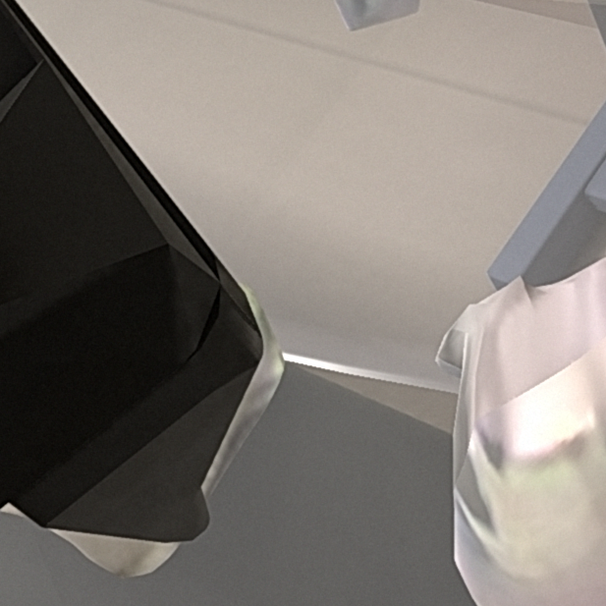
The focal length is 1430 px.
**Tell me if the spot at (73, 397) is beyond 0.04 meters from the camera.
1: Yes
2: No**
1: Yes

**depth from camera for the spot at (129, 319)
1: 0.09 meters
2: 0.28 meters
3: 0.50 meters
4: 0.15 meters**
1: 0.09 meters

**Camera-to-spot at (100, 367) range?
1: 0.09 meters
2: 0.18 meters**
1: 0.09 meters

**depth from camera for the spot at (503, 537)
1: 0.88 meters
2: 0.45 meters
3: 0.23 meters
4: 1.73 meters**
3: 0.23 meters

**So how far away from us is the spot at (586, 568) in this picture?
1: 0.45 meters
2: 0.22 meters
3: 0.92 meters
4: 0.11 meters**
2: 0.22 meters

**Which of the spot at (533, 447) or the spot at (81, 259) is the shorter distance from the camera?
1: the spot at (533, 447)
2: the spot at (81, 259)**
2: the spot at (81, 259)

